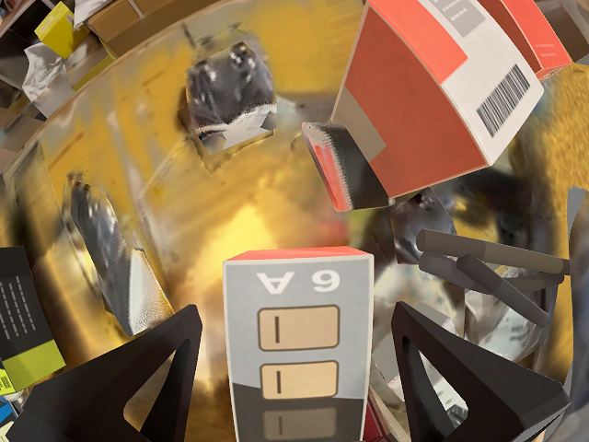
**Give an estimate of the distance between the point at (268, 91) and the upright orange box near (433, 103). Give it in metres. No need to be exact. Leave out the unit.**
0.09

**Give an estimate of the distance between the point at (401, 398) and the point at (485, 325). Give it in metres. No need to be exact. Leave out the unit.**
0.07

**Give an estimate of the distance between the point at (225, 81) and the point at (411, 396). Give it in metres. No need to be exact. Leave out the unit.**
0.15

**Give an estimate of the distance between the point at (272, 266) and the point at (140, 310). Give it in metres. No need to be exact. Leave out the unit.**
0.08

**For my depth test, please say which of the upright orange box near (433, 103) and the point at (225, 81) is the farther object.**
point at (225, 81)

